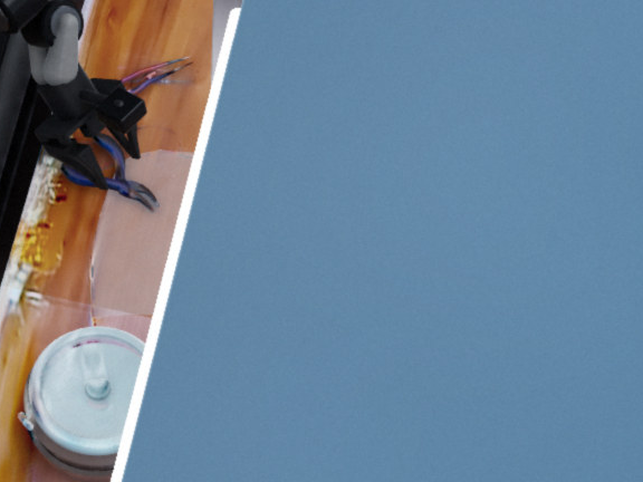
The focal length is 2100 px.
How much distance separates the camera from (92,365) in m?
2.27

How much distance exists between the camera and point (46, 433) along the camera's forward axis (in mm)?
2233

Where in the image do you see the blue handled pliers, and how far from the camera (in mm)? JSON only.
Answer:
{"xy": [116, 154], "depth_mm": 2506}

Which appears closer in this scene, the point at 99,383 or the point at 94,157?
the point at 99,383

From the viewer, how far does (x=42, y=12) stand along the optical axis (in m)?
2.35

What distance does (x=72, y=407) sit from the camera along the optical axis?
88.21 inches

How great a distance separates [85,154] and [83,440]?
1.166 feet

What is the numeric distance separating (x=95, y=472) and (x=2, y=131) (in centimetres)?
102.2

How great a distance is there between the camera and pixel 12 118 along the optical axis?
3.19 m

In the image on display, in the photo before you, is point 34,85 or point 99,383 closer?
point 99,383

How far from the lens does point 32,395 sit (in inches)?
88.11

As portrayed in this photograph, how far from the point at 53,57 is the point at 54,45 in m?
0.01

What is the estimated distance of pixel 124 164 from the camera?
8.209ft

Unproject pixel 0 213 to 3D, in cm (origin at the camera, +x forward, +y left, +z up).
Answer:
(320.4, 49.0, 4.2)

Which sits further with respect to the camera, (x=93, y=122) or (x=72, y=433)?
(x=93, y=122)

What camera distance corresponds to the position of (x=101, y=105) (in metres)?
2.35

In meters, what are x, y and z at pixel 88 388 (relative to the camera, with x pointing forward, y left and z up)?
(2.251, 0.250, -0.159)

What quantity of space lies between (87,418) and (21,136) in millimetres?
1114
